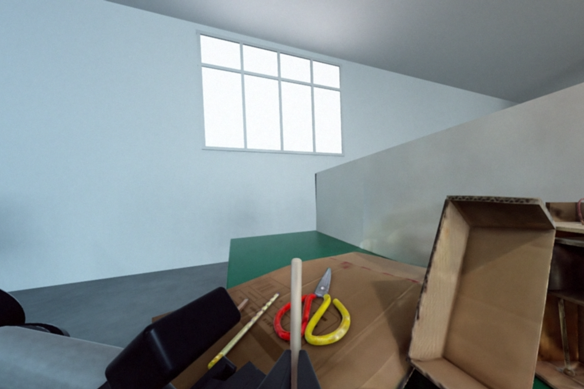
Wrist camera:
The approach depth from the fingertips to the scissors at (314, 340) is about 16.3 cm.
The separation between the fingertips and the open brown cardboard box at (471, 253) measures 31.8 cm.
Looking down the gripper's axis, the fingertips are behind the thin spotted stick at (232, 344) by 16.9 cm.
